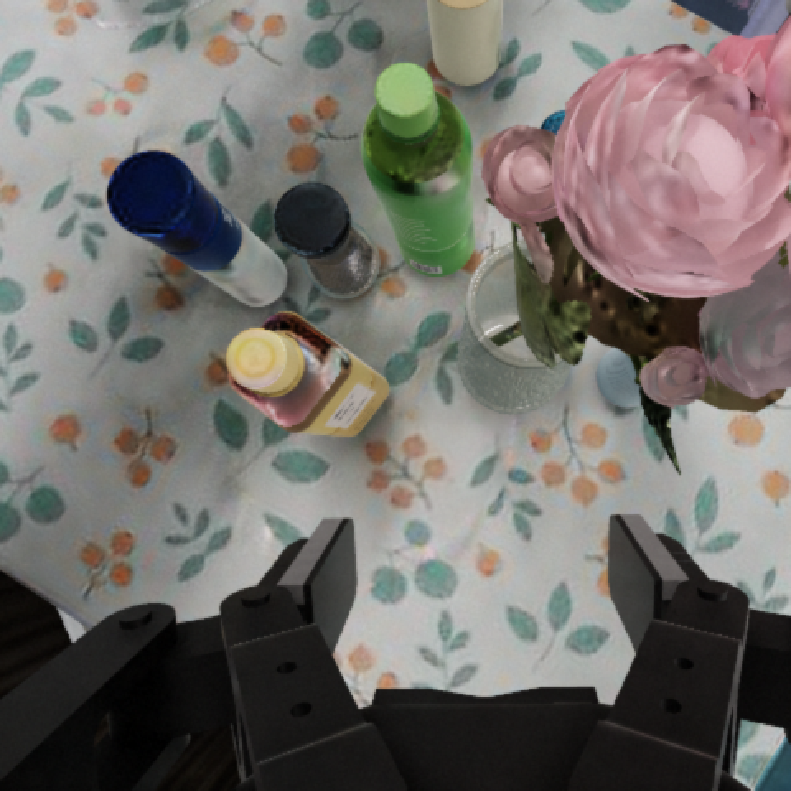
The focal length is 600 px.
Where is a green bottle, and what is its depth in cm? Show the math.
Position in the image: (439, 228)
Endpoints: (376, 196), (472, 177)
Span in pixels = sqrt((472 - 376)^2 + (196 - 177)^2) = 98 px
True span: about 5.8 cm
Distance from the camera = focal length * true span / span in pixels = 600 * 5.8 / 98 = 35.5 cm
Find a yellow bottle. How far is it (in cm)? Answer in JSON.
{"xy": [356, 393], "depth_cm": 38.1}
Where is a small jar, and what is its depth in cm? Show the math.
Position in the image: (335, 274)
Endpoints: (315, 286), (375, 244)
Span in pixels = sqrt((375 - 315)^2 + (286 - 244)^2) = 73 px
True span: about 5.7 cm
Distance from the camera = focal length * true span / span in pixels = 600 * 5.7 / 73 = 46.8 cm
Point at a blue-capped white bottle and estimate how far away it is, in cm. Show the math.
Position in the image: (261, 282)
Endpoints: (214, 284), (253, 232)
Span in pixels = sqrt((253 - 214)^2 + (284 - 232)^2) = 65 px
True span: about 4.7 cm
Distance from the camera = focal length * true span / span in pixels = 600 * 4.7 / 65 = 43.4 cm
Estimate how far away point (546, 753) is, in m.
0.071
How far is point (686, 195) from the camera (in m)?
0.142
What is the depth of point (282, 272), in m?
0.479
